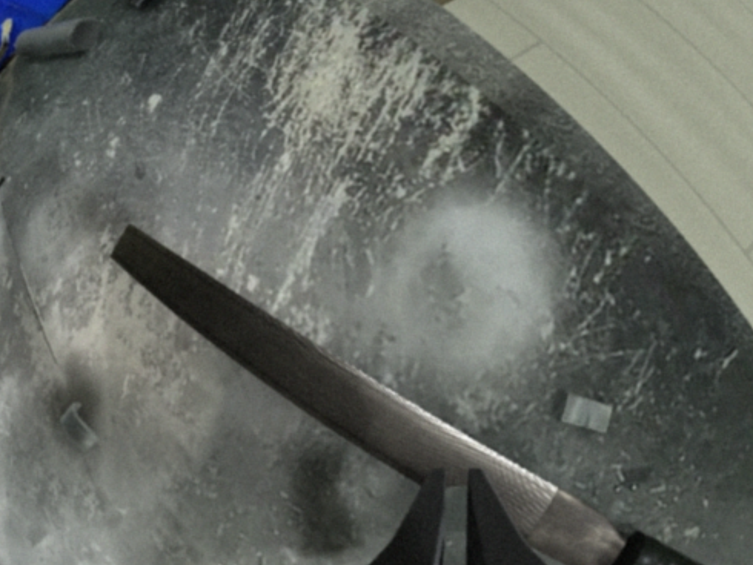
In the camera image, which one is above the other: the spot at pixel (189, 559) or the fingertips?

The fingertips

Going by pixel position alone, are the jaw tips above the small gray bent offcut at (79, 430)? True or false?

False

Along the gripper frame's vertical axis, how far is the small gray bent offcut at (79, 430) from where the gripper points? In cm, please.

2.6 cm down

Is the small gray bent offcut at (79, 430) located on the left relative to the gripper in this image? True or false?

True

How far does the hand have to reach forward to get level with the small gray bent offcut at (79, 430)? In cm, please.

3.5 cm

